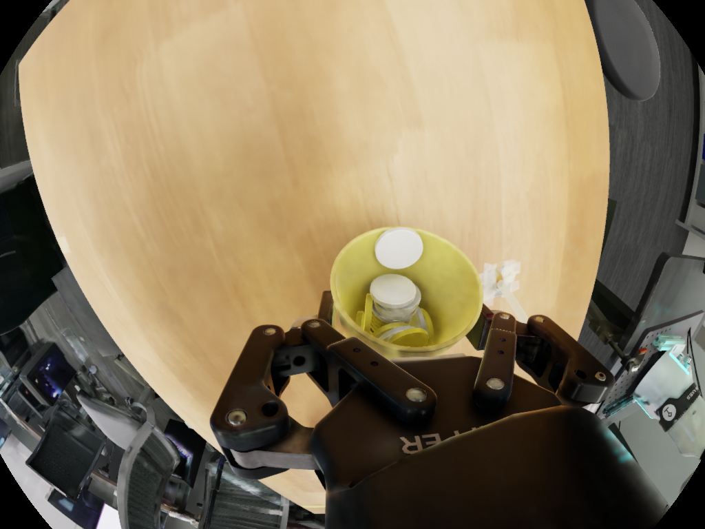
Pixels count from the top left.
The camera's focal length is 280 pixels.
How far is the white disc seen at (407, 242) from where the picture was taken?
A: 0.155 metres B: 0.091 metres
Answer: A
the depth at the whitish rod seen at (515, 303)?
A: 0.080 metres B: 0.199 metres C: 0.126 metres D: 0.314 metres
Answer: B
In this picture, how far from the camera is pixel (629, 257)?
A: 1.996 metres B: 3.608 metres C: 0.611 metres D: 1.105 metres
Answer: D
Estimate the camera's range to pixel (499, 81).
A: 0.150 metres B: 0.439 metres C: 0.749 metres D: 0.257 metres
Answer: A
